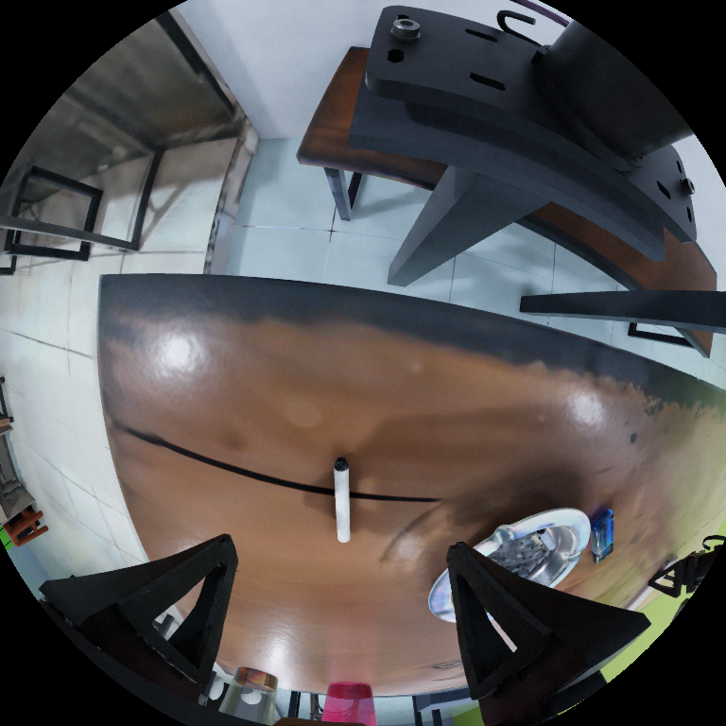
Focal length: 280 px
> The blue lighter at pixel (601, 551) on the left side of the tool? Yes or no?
no
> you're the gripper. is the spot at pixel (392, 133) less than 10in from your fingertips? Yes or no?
yes
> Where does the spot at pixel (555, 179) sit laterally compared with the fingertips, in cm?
That's 10cm to the right.
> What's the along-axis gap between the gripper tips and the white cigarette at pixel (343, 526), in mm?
Around 30mm forward.
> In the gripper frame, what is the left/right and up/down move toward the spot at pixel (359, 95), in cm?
Shift 1cm to the right and 20cm up.
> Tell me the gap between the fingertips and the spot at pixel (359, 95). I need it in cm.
My estimate: 20cm.
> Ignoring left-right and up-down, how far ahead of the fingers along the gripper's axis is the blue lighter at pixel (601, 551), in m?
Still 0.03m.
